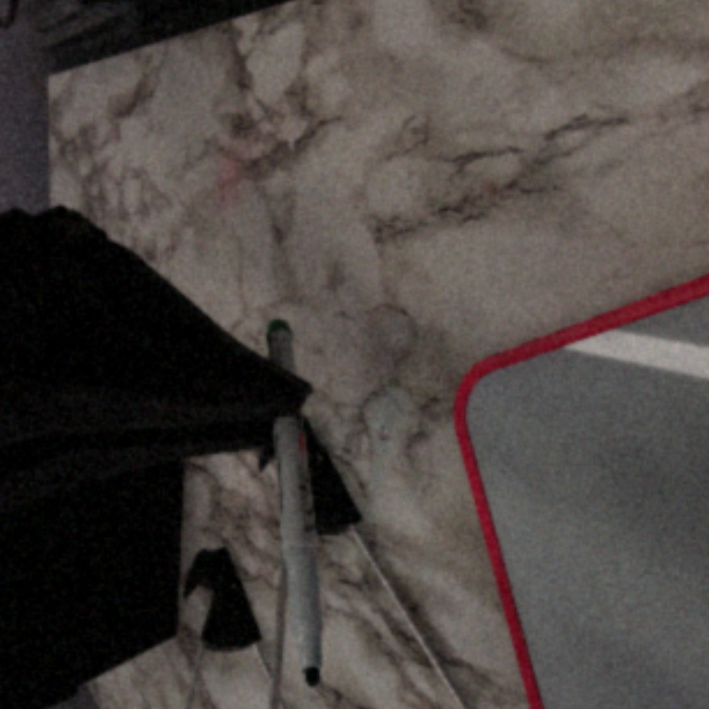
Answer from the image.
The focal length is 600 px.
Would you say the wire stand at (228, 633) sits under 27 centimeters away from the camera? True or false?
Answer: False
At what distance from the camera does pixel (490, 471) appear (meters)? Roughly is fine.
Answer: 0.24 meters
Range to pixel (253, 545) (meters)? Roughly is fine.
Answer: 0.40 meters
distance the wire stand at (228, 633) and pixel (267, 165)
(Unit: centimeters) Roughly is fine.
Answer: 30 centimeters
